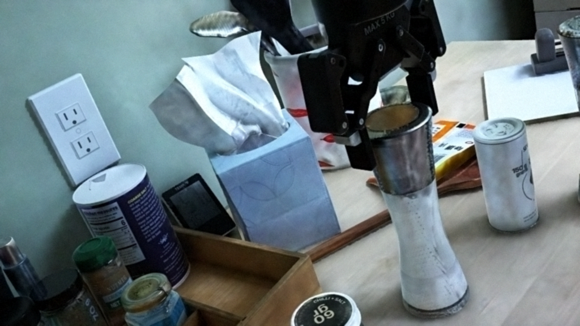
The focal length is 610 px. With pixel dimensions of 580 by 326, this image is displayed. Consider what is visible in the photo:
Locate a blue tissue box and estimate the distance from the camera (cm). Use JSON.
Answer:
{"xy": [278, 196], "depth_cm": 68.1}

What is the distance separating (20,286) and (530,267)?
0.492 m

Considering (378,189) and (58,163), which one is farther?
(378,189)

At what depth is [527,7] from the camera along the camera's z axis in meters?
1.392

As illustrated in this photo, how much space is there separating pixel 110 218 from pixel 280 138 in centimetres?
20.2

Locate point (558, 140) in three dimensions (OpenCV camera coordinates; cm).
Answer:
(33.2, -2.8, 75.7)

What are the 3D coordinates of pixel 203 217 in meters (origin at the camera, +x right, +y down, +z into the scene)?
(-0.111, 0.070, 0.781)

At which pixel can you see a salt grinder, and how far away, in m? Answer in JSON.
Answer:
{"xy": [440, 293], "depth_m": 0.545}

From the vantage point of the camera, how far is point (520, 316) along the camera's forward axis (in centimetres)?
52.9

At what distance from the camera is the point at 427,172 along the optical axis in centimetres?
50.0

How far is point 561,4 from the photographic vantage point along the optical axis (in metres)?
1.220

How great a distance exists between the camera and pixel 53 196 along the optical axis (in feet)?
2.295

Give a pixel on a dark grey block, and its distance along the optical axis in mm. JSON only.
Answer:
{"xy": [554, 58], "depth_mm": 905}

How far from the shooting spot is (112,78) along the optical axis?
28.79 inches

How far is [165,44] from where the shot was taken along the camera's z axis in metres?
0.774

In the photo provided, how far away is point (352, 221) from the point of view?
736mm

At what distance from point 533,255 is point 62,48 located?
0.543m

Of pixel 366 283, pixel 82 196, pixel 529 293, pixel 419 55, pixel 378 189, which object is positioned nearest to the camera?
pixel 419 55

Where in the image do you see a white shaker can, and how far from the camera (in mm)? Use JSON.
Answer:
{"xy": [498, 151], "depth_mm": 585}

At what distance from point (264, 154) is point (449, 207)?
0.727ft

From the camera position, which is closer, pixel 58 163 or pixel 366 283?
pixel 366 283
